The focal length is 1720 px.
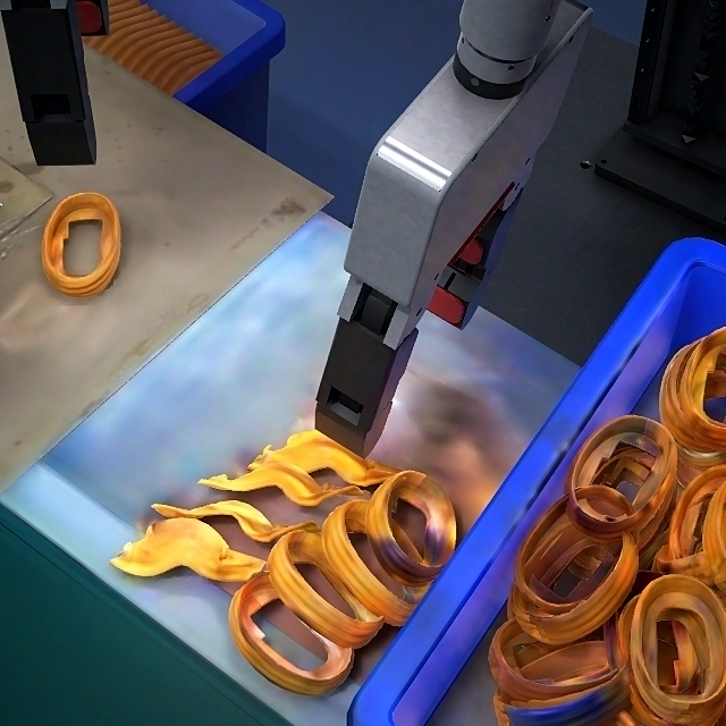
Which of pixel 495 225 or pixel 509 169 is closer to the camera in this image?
pixel 509 169

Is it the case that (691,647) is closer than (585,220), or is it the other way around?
(691,647)

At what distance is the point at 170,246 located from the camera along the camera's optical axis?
4.371ft

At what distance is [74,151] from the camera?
3.730 feet

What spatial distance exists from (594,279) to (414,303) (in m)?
0.836

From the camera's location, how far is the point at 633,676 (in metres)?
1.028

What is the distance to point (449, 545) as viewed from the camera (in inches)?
44.89

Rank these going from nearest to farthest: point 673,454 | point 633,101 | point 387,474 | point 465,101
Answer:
1. point 465,101
2. point 673,454
3. point 387,474
4. point 633,101

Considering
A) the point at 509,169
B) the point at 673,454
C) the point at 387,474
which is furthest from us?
the point at 387,474

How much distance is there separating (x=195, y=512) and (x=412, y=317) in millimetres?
251

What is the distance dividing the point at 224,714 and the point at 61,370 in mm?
303

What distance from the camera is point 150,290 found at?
1.305m

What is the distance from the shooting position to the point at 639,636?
1.004 m

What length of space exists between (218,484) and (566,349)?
0.635 m

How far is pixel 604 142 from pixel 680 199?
123 mm

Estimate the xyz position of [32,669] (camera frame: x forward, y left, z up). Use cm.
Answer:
(111.5, 21.4, -19.9)

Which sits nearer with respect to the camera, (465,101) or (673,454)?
(465,101)

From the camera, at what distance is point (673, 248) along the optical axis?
1176 mm

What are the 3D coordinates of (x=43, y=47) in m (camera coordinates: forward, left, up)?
(1.062, 0.197, 0.195)

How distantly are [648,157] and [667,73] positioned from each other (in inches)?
3.88

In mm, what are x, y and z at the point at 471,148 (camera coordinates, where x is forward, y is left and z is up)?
(895, -56, 112)

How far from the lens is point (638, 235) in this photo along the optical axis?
181.4 cm

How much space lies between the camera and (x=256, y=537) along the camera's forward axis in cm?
114.8
